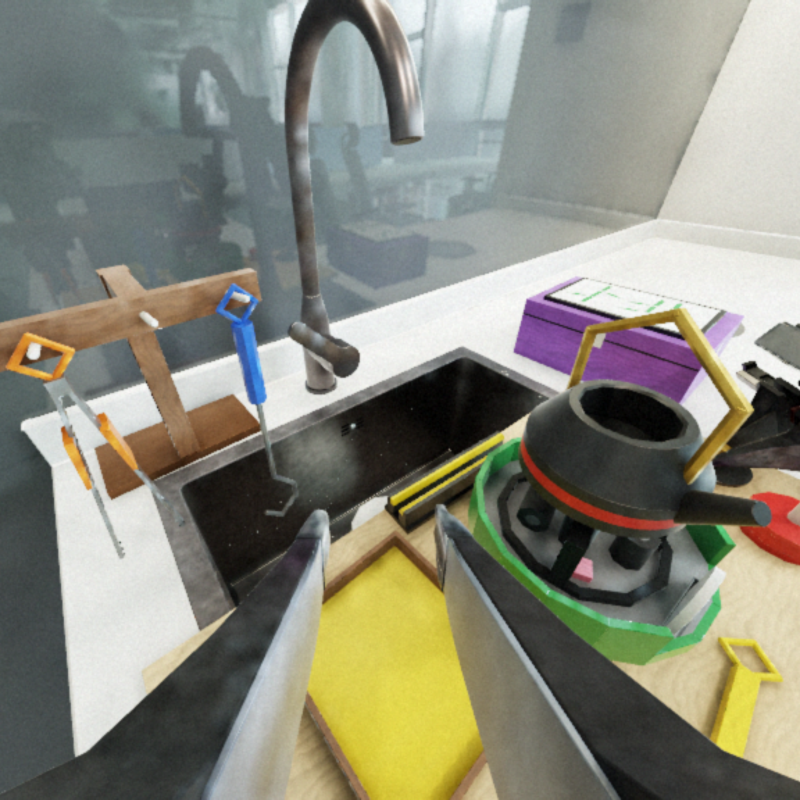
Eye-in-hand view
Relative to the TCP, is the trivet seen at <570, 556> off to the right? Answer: Yes.
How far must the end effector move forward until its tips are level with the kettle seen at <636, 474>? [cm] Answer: 8.1cm.
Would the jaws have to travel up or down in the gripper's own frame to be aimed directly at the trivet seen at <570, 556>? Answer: Down.
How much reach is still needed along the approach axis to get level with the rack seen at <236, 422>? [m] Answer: 0.336m.
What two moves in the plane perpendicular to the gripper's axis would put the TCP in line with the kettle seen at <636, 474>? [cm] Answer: Right by 13.4cm, down by 3.5cm.
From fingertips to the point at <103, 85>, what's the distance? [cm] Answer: 44.0cm.
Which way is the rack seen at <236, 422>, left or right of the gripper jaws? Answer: Left.
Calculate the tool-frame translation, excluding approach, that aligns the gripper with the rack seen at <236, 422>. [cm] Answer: Left by 16.4cm, down by 12.9cm.
